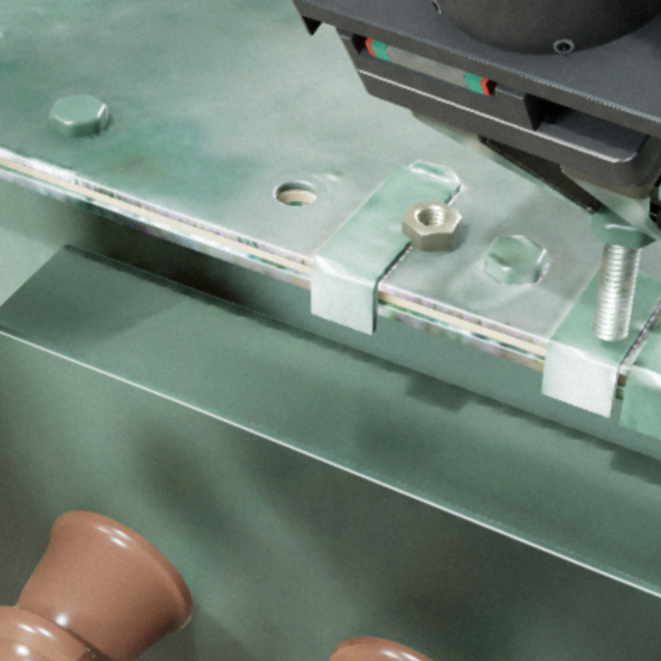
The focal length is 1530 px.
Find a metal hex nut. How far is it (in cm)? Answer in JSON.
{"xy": [434, 212], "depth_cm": 43.7}
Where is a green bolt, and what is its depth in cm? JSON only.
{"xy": [601, 221], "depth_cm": 37.3}
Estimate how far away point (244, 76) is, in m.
0.50
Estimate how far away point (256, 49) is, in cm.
51.5
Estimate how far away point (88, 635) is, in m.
0.50
